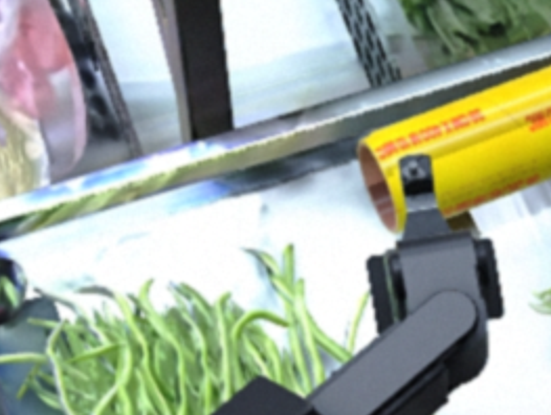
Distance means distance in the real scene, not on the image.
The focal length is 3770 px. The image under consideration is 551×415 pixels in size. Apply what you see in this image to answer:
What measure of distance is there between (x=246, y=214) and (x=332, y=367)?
7.18 inches

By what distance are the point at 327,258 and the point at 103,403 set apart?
0.264 m

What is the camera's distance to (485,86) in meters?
3.294

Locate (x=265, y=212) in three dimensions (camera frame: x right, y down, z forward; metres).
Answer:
(-0.009, 0.005, 3.277)

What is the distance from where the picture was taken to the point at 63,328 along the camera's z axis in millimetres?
3176

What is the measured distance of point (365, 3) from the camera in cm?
360.9

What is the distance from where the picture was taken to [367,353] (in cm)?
283.0

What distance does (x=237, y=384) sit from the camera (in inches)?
122.82

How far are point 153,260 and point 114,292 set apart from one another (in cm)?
10.3

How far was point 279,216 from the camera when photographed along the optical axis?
3.273 meters

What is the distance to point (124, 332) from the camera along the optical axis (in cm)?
315.7

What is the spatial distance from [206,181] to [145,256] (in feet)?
0.314

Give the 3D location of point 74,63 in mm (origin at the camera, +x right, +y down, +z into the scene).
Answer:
(-193, -138, 3624)

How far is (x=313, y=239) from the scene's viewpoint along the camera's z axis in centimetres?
325.4

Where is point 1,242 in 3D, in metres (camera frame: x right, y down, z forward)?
(-0.238, 0.030, 3.277)

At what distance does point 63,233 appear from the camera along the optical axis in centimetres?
327.8
